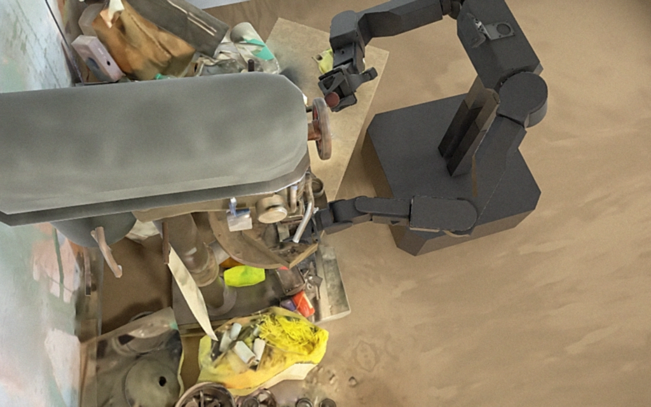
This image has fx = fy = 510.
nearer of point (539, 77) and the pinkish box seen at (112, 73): Point (539, 77).
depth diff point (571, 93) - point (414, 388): 0.6 metres.
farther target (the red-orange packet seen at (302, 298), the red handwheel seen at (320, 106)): The red-orange packet.
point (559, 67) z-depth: 2.7 metres.
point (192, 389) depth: 1.6 metres.
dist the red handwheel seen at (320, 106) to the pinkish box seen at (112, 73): 1.2 metres.
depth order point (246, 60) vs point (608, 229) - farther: Point (608, 229).
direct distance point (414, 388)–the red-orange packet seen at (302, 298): 0.6 metres.
